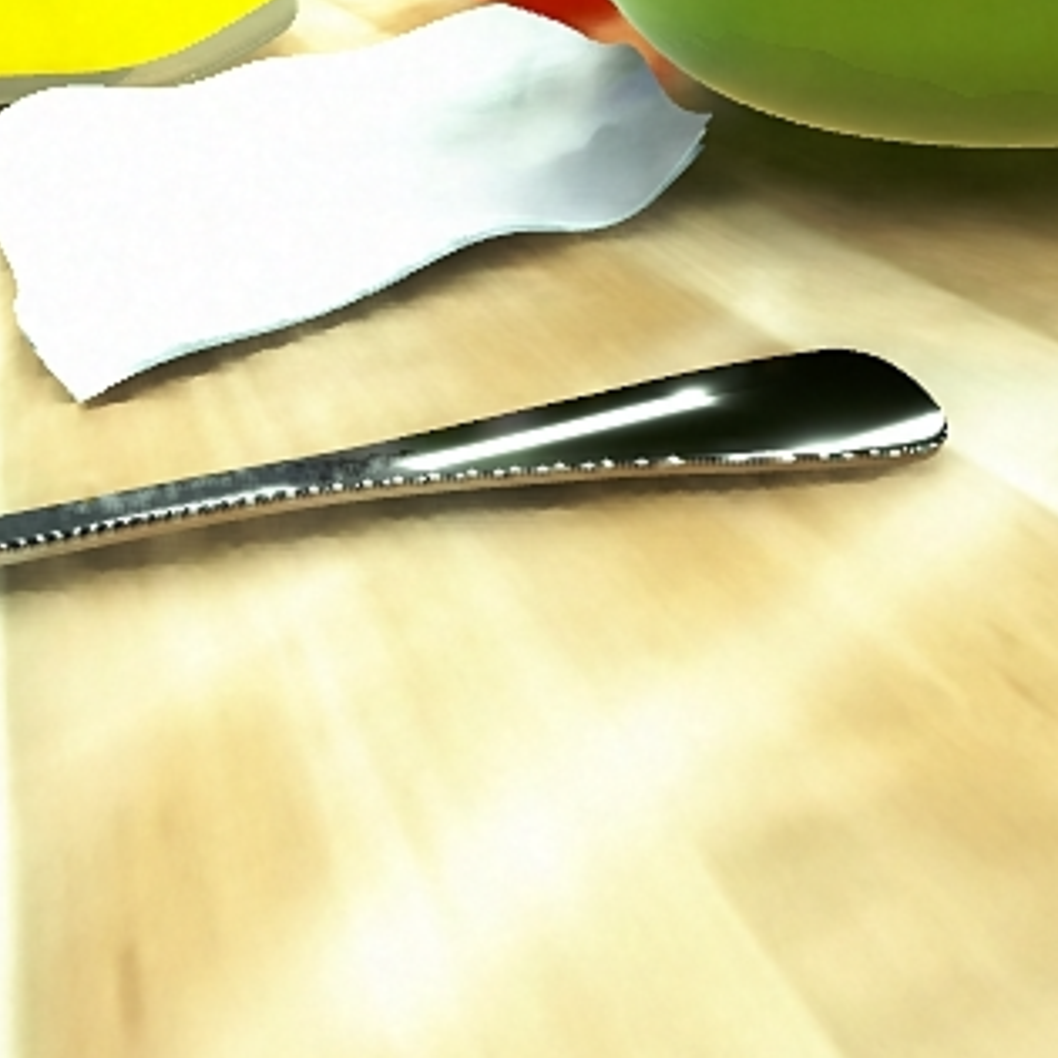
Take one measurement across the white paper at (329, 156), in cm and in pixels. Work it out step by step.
Real size ≈ 14.1 cm
Edge pixels: (10, 262), (641, 53)
Size in the image = √((641 − 10)² + (262 − 53)²) = 665 px
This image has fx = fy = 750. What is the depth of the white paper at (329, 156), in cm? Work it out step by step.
Distance = focal length × real size ÷ size in the image = 750 × 14.1 ÷ 665 = 15.9 cm
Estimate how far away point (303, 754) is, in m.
0.069
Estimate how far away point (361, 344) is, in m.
0.118
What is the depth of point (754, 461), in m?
0.082
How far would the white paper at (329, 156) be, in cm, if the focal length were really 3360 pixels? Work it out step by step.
Distance = focal length × real size ÷ size in the image = 3360 × 14.1 ÷ 665 = 71.2 cm
